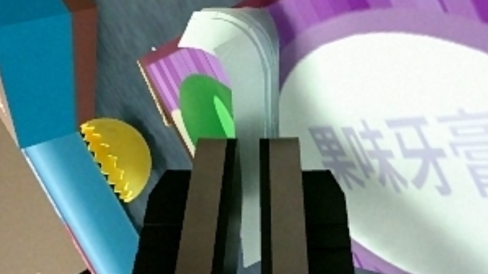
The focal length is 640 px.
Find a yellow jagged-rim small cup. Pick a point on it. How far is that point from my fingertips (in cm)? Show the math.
Where the fingertips would meet: at (249, 201), depth: about 11.0 cm
Yellow jagged-rim small cup: at (123, 159), depth: about 33.5 cm
Ahead = object depth - fingertip depth = 33.5 - 11.0 = 22.5 cm
Right of the fingertips: about -7.8 cm
Down from the fingertips: about 2.7 cm
Distance = sqrt(ahead^2 + right^2 + down^2) = sqrt(22.5^2 + (-7.8)^2 + 2.7^2) = 24.0 cm
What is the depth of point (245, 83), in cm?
10.2
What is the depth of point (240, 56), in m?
0.099
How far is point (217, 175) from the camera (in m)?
0.100
